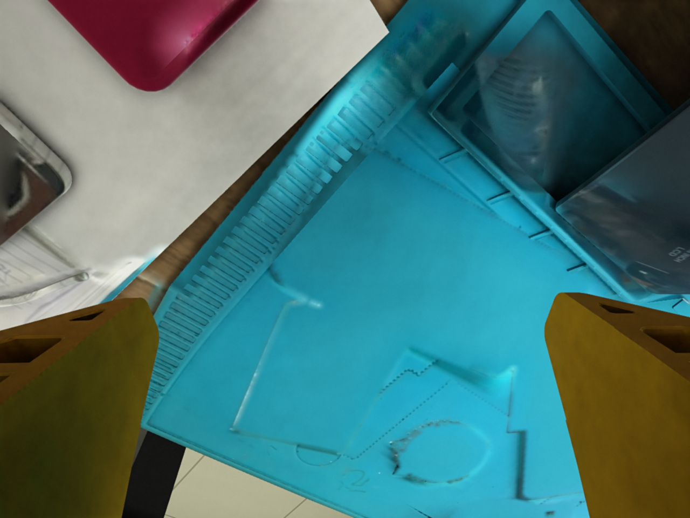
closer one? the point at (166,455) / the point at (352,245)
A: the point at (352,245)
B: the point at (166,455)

A

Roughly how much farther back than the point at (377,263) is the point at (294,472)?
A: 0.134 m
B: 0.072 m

B

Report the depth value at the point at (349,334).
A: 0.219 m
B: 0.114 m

A

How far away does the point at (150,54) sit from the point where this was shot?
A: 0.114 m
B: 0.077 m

A

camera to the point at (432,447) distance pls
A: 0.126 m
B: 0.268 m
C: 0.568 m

B

